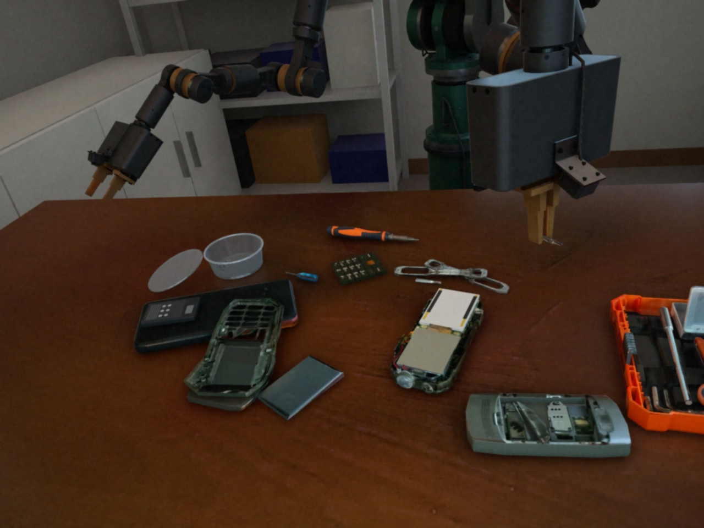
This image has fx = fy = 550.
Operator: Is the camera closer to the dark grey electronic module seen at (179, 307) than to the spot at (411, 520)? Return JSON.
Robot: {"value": false}
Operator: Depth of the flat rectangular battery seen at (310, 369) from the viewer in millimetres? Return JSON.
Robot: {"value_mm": 486}
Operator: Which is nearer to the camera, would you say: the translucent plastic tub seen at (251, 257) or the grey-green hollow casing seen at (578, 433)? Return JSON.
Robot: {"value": "grey-green hollow casing"}
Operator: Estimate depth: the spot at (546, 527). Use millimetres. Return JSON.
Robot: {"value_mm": 342}
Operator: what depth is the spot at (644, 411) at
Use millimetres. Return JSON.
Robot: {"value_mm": 386}
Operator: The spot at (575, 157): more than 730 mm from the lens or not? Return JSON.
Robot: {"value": false}
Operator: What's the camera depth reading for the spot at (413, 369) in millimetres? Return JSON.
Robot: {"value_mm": 452}
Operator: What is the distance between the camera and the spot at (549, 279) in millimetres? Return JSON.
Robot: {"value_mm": 569}
